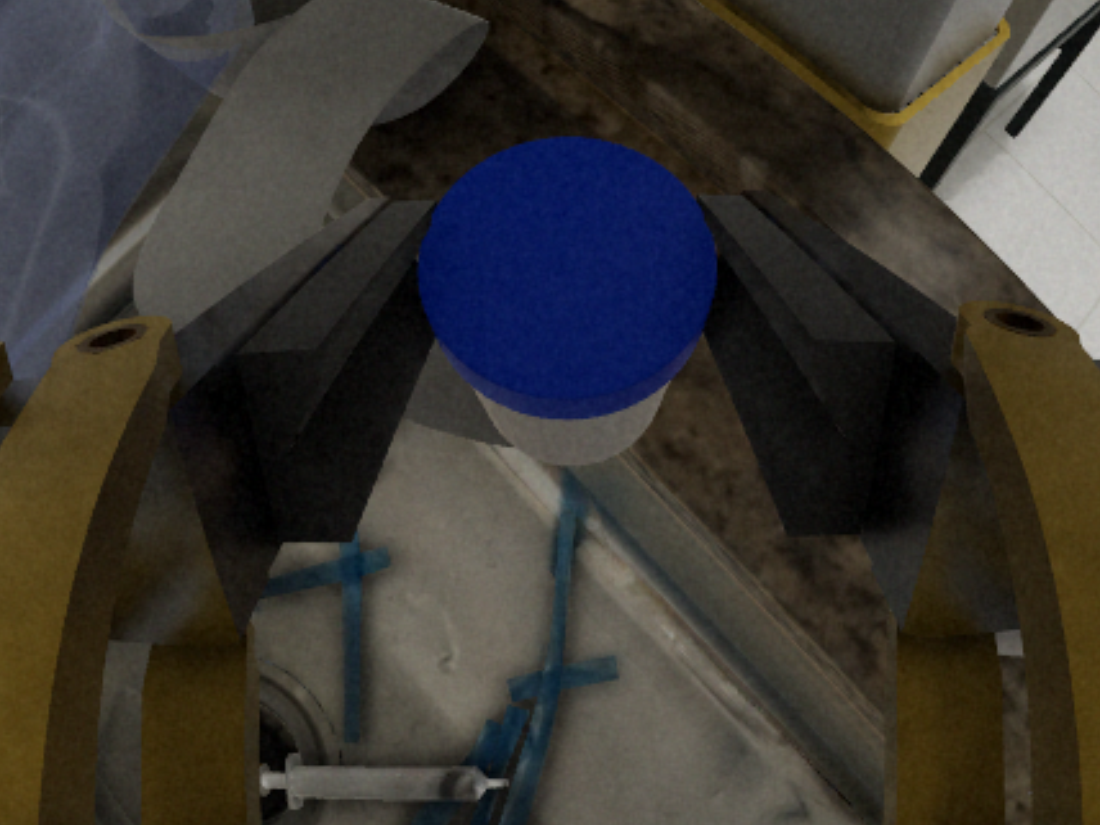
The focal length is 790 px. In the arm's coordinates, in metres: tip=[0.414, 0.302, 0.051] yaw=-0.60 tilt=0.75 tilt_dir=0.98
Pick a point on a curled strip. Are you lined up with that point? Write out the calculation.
Curled strip: pixel (399, 50)
Where the gripper would land, going straight down: (572, 347)
Gap right in the image ≈ -0.050 m
Gap up in the image ≈ 0.104 m
Image right, in the arm's axes = (cos(yaw), sin(yaw)) = (cos(-0.60), sin(-0.60)) = (0.825, -0.565)
Image up, in the arm's axes = (-sin(yaw), cos(yaw)) = (0.565, 0.825)
Move = gap right × image right + gap up × image up = -0.050 × (0.825, -0.565) + 0.104 × (0.565, 0.825) = (0.018, 0.114) m
New position = tip + move = (0.414, 0.302) + (0.018, 0.114) = (0.432, 0.416) m
Length of the move = √(0.018² + 0.114²) = 0.115 m
Lined up (within 0.02 m)? 0.115 ≥ 0.02, so no
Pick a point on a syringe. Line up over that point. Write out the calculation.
Syringe: pixel (312, 785)
Where the gripper would land, going straight down: (572, 347)
Gap right in the image ≈ -0.126 m
Gap up in the image ≈ -0.131 m
Image right, in the arm's axes = (cos(yaw), sin(yaw)) = (cos(-0.60), sin(-0.60)) = (0.825, -0.565)
Image up, in the arm's axes = (-sin(yaw), cos(yaw)) = (0.565, 0.825)
Move = gap right × image right + gap up × image up = -0.126 × (0.825, -0.565) + (-0.131) × (0.565, 0.825) = (-0.178, -0.037) m
New position = tip + move = (0.414, 0.302) + (-0.178, -0.037) = (0.236, 0.265) m
Length of the move = √((-0.178)² + (-0.037)²) = 0.182 m
Already lined up (within 0.02 m)? 0.182 ≥ 0.02, so no
